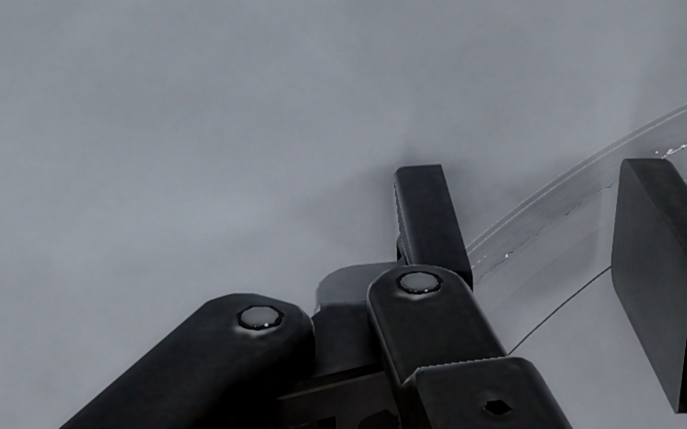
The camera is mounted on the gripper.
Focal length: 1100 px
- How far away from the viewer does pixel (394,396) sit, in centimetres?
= 11.1
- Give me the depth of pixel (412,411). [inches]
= 4.0
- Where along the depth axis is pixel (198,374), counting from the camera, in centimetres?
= 10.9
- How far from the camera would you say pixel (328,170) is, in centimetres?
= 16.8
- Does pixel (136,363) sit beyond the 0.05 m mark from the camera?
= yes
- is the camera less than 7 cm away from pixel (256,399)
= no
